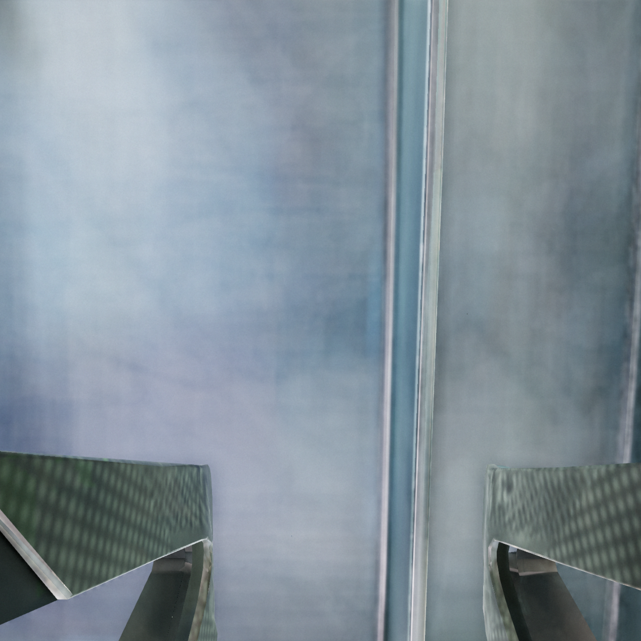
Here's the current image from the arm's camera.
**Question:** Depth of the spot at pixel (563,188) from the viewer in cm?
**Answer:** I'd say 11.3 cm.

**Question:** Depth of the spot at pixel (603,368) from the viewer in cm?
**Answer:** I'd say 11.7 cm.

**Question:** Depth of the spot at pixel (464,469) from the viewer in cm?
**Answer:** I'd say 12.0 cm.

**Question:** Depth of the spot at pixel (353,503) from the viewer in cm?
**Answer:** I'd say 12.1 cm.

